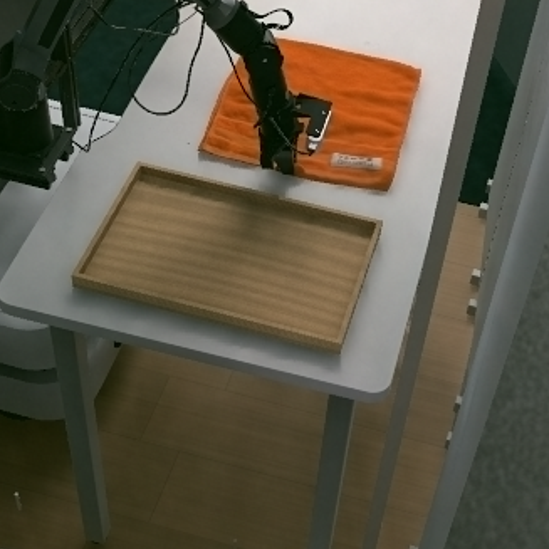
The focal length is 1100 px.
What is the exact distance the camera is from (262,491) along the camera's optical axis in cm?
229.2

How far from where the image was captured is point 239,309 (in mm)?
1625

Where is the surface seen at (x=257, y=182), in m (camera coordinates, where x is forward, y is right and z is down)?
(1.834, -0.026, -0.150)

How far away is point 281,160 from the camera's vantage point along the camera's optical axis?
181.5 cm

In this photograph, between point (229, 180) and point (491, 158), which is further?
point (491, 158)

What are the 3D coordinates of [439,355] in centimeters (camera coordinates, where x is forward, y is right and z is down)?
(257.6, 39.0, 19.1)

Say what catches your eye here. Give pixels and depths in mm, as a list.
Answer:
- wooden tray wall [99, 286]: 1632 mm

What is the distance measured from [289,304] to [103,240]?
0.308 meters

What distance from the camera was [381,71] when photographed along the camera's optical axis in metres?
2.044

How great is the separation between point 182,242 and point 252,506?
769mm

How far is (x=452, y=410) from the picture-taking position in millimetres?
2463

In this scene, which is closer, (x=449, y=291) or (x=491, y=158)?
(x=449, y=291)

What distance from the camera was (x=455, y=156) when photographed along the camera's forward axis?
1.216 meters

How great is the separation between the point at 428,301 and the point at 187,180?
0.572 m

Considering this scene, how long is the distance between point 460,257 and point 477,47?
5.639 feet

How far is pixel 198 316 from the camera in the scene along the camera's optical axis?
1615 mm

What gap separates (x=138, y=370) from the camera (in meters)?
2.503

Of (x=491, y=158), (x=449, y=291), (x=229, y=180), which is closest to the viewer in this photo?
(x=229, y=180)
